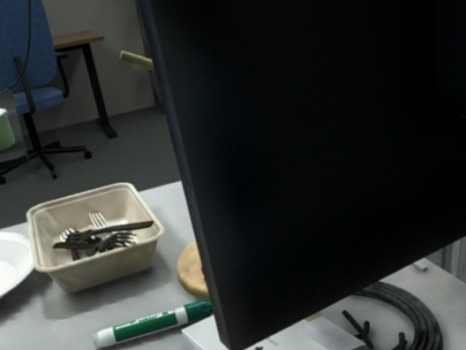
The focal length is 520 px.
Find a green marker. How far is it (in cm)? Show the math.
Position in the image: (161, 322)
Opposite edges: (93, 341), (186, 314)
Size in pixels = √((186 - 93)² + (341 - 314)²) = 97 px
Real size ≈ 9.4 cm
Distance from the camera = focal length × real size / size in pixels = 520 × 9.4 / 97 = 50.4 cm
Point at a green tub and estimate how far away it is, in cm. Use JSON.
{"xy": [2, 136], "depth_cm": 103.5}
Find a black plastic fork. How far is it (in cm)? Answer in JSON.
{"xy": [139, 225], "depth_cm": 62.3}
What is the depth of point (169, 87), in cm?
18.7
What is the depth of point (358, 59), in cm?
22.4
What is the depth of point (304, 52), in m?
0.210
